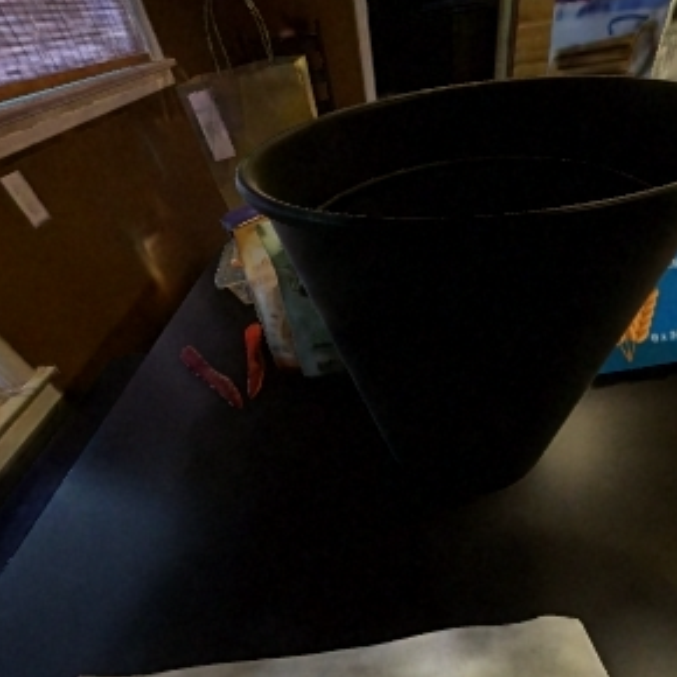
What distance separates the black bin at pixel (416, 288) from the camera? roughly 7.0 inches
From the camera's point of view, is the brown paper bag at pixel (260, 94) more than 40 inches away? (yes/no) no
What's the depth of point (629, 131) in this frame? roughly 11.3 inches
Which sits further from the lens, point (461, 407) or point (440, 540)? point (440, 540)
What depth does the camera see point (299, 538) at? roughly 13.4 inches
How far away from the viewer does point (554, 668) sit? roughly 7.7 inches
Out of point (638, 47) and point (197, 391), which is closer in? point (197, 391)
